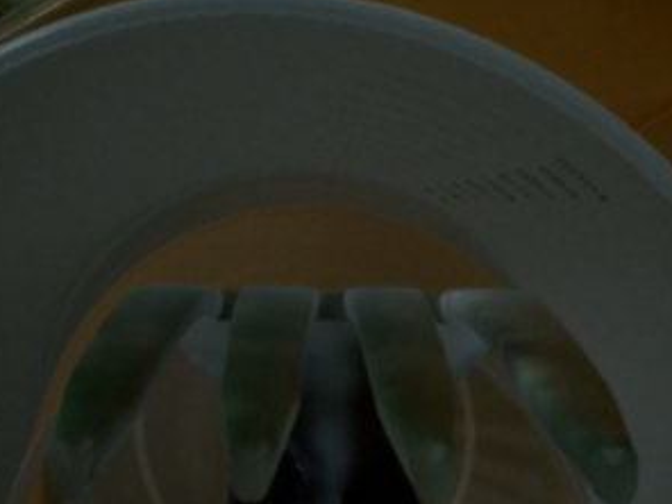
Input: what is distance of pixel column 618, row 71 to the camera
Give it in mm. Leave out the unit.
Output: 257
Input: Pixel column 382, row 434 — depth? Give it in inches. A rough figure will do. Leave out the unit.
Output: 4
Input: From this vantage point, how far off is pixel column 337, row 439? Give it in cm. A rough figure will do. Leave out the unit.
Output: 10
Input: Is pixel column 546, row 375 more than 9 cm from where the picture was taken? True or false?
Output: False.
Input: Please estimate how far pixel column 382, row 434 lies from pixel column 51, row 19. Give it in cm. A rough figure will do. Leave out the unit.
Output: 18
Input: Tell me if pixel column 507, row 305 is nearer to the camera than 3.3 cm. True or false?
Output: False.
